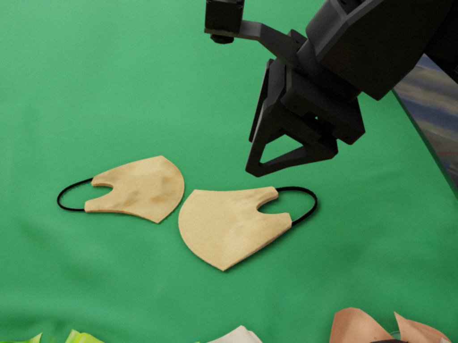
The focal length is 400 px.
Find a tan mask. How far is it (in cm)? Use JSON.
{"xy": [153, 200], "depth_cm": 46.5}
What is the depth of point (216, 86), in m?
0.660
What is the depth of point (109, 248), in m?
0.426
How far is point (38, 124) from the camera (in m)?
0.622
